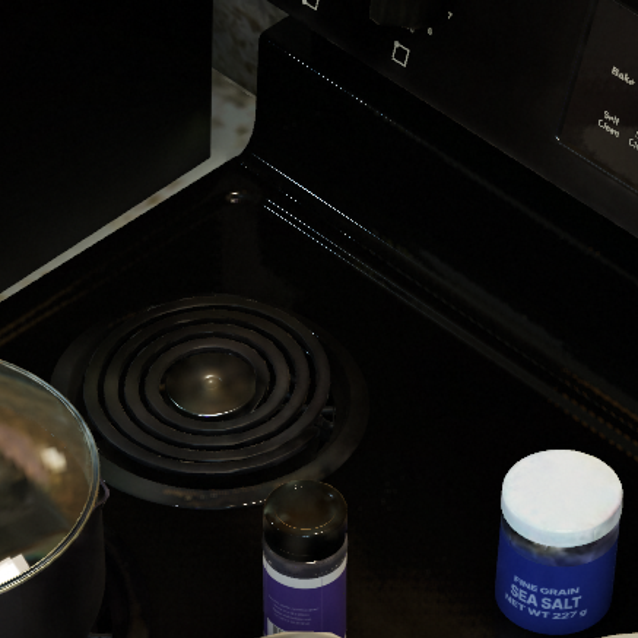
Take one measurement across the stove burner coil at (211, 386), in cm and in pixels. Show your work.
Actual size ≈ 14.5 cm
Endpoints: (87, 412), (328, 362)
Size in pixels = √((328 − 87)² + (412 − 362)²) = 246 px
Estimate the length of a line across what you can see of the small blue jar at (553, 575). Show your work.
Actual size ≈ 6.5 cm
Endpoints: (496, 572), (614, 580)
Size in pixels = √((614 − 496)² + (580 − 572)²) = 118 px
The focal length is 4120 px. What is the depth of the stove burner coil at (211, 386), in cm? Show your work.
Distance from the camera = focal length × actual size ÷ size in pixels = 4120 × 14.5 ÷ 246 = 242.8 cm
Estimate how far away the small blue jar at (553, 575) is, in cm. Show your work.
Distance from the camera = focal length × actual size ÷ size in pixels = 4120 × 6.5 ÷ 118 = 226.9 cm
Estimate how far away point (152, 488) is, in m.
2.352
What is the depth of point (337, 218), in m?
2.506
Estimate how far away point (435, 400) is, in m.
2.407
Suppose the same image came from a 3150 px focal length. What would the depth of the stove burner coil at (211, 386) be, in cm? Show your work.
Distance from the camera = focal length × actual size ÷ size in pixels = 3150 × 14.5 ÷ 246 = 185.7 cm
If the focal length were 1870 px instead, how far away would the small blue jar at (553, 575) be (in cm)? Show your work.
Distance from the camera = focal length × actual size ÷ size in pixels = 1870 × 6.5 ÷ 118 = 103.0 cm
